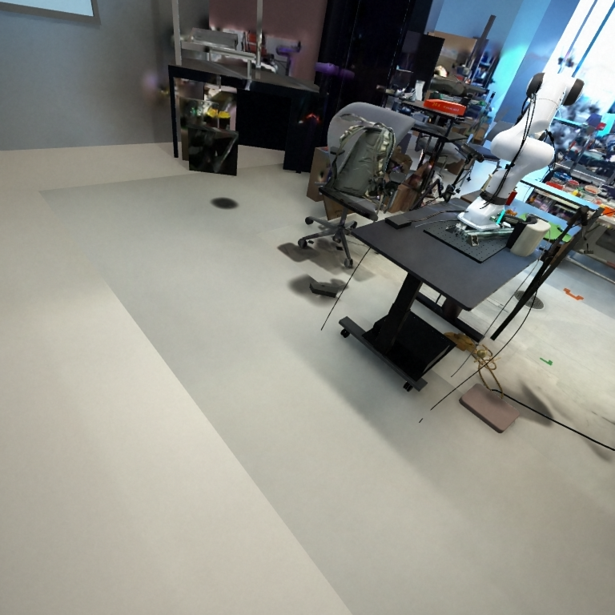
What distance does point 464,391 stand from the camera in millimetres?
1881

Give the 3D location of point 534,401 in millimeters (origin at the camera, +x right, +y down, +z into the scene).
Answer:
(1265, 524, 1918)

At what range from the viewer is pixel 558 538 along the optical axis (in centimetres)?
137.2

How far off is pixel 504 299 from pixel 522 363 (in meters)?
0.705

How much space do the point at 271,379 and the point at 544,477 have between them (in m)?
1.329

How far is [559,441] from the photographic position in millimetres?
1738

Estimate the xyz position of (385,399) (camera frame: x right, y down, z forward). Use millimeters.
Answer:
(394, 467, 1738)

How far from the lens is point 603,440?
1.798m

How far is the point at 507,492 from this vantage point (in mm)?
1479

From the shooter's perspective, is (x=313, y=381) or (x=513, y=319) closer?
(x=313, y=381)

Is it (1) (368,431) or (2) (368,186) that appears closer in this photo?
(1) (368,431)

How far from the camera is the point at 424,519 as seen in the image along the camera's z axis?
1334 mm

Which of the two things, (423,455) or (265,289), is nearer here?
(423,455)

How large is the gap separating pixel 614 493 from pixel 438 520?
921 mm

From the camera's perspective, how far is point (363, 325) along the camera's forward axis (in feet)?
7.038

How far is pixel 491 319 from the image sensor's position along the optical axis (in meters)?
2.447

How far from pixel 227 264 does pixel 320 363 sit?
100.8 cm
